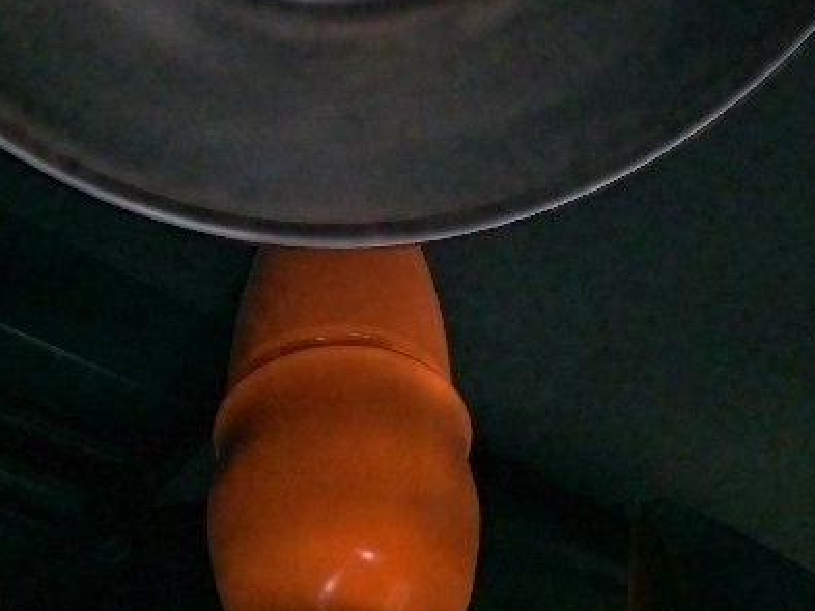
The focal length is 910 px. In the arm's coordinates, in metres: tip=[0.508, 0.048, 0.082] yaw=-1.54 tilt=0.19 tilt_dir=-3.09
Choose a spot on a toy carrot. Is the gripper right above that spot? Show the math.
Toy carrot: pixel (301, 535)
Spot straight below the gripper: (324, 134)
Error right in the picture ≈ -0.001 m
Error up in the picture ≈ -0.014 m
Picture right, in the arm's axes = (cos(yaw), sin(yaw)) = (cos(-1.54), sin(-1.54)) = (0.031, -1.000)
Picture up, in the arm's axes = (-sin(yaw), cos(yaw)) = (1.000, 0.031)
Move = error right * picture right + error up * picture up = -0.001 * (0.031, -1.000) + (-0.014) * (1.000, 0.031) = (-0.014, 0.001) m
New position = tip + move = (0.508, 0.048) + (-0.014, 0.001) = (0.494, 0.049) m
Distance to move = sqrt((-0.014)^2 + 0.001^2) = 0.014 m
Lined up (within 0.02 m)? 0.014 < 0.02, so yes
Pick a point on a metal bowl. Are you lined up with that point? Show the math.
Metal bowl: pixel (529, 92)
Spot straight below the gripper: (324, 134)
Error right in the picture ≈ 0.029 m
Error up in the picture ≈ 0.023 m
Picture right, in the arm's axes = (cos(yaw), sin(yaw)) = (cos(-1.54), sin(-1.54)) = (0.031, -1.000)
Picture up, in the arm's axes = (-sin(yaw), cos(yaw)) = (1.000, 0.031)
Move = error right * picture right + error up * picture up = 0.029 * (0.031, -1.000) + 0.023 * (1.000, 0.031) = (0.024, -0.028) m
New position = tip + move = (0.508, 0.048) + (0.024, -0.028) = (0.532, 0.020) m
Distance to move = sqrt(0.024^2 + (-0.028)^2) = 0.037 m
Lined up (within 0.02 m)? 0.037 >= 0.02, so no
